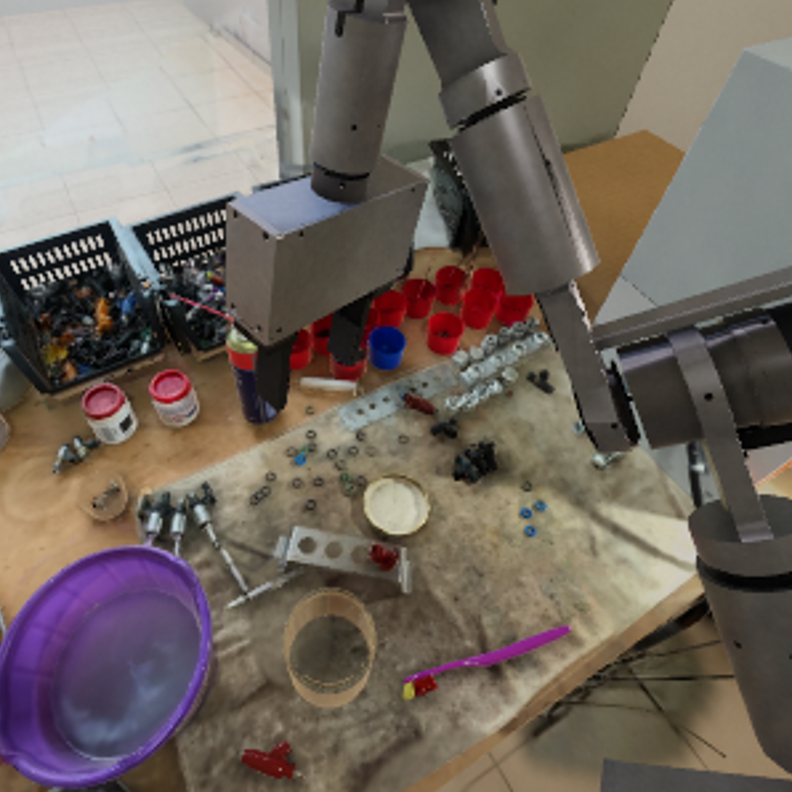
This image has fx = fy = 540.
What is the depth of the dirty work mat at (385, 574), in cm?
60.4
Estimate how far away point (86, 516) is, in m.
0.67
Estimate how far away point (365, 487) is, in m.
0.70
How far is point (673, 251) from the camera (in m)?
0.61
